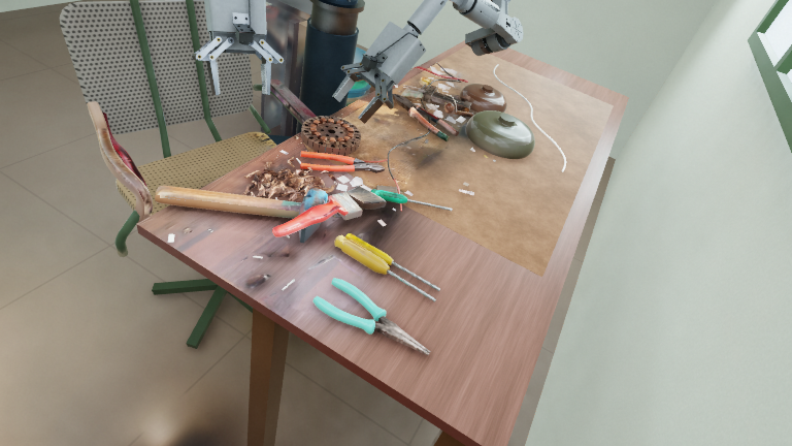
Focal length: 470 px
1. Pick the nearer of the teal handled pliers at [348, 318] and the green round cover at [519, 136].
teal handled pliers
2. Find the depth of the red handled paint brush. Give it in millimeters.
821
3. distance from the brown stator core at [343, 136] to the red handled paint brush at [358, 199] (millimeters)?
230
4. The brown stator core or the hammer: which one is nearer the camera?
hammer
